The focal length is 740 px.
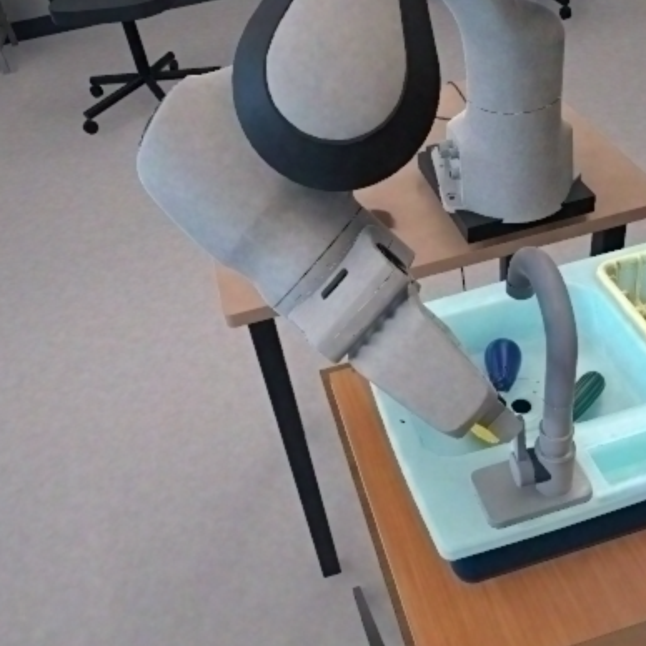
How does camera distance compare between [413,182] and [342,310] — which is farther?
[413,182]

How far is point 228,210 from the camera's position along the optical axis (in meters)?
0.435

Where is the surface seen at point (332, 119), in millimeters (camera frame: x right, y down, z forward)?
(4, -92, 335)

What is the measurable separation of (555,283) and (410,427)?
0.212 m

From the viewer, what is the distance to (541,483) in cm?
52.8

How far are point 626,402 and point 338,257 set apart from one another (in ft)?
1.201

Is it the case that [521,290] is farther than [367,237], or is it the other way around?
[521,290]

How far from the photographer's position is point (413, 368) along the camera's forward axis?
393 millimetres

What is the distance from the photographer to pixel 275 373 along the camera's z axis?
3.523 feet

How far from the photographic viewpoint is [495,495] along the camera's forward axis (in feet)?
1.773

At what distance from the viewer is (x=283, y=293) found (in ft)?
1.477

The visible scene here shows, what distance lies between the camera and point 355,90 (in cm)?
33.1

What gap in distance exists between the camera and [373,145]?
34.4cm

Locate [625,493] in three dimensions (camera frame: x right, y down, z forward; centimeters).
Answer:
(21.9, 12.4, 53.2)

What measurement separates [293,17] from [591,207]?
0.688 metres

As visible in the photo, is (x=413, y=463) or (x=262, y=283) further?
(x=413, y=463)

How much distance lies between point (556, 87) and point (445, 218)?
232mm

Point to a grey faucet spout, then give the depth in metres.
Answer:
[553,302], 0.439 metres
